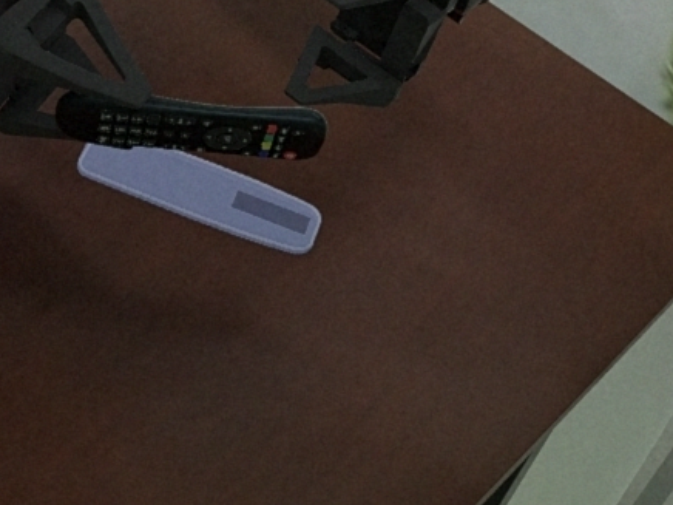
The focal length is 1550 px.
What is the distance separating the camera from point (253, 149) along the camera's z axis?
0.848m

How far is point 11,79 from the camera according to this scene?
835mm

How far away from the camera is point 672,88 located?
127.3 cm

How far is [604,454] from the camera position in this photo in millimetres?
1472

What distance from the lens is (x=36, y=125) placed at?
2.759ft

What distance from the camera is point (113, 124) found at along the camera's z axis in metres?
0.821
